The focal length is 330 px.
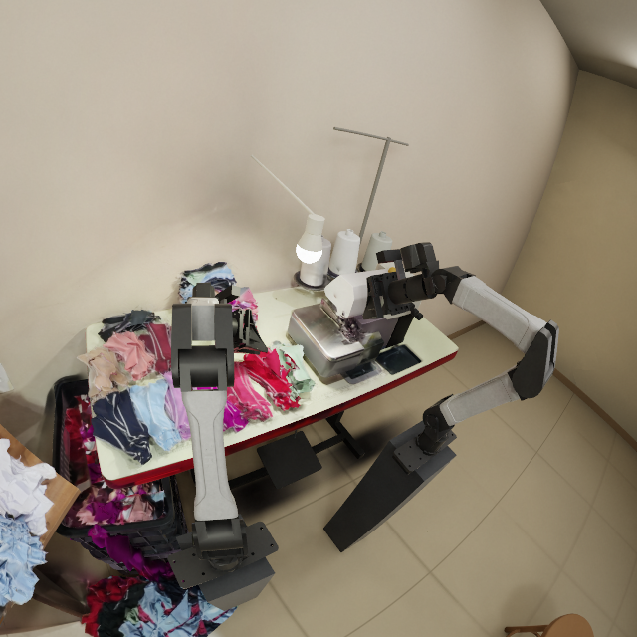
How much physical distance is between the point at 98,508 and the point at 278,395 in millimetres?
560

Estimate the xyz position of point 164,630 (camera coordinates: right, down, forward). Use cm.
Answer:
(-51.8, 105.1, 65.3)

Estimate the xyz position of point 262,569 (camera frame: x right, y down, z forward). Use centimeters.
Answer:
(-10.4, 46.3, 47.3)

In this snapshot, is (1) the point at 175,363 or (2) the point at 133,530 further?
(2) the point at 133,530

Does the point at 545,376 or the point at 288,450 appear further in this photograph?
the point at 288,450

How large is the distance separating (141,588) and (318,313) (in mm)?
1162

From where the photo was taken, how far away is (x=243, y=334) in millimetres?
788

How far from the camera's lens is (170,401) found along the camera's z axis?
0.710 m

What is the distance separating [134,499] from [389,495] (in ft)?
2.242

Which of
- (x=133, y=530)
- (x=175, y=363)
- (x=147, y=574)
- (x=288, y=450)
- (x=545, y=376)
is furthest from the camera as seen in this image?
(x=288, y=450)

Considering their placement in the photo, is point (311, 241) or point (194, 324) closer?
point (194, 324)

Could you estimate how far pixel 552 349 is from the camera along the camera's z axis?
0.491 metres

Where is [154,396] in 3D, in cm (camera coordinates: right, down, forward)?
(-38.9, 18.5, 69.6)

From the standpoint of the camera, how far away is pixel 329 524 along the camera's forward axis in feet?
3.825

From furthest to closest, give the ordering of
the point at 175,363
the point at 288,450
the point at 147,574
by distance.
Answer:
the point at 288,450 > the point at 147,574 > the point at 175,363

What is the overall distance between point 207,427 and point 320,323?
0.556m

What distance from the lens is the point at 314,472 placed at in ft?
4.742

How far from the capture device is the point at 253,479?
134.8 centimetres

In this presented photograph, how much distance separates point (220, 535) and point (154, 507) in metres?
0.443

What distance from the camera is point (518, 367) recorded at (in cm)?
49.8

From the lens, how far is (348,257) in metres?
1.187

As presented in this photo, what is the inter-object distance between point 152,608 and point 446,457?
1.086 meters

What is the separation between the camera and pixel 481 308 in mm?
560
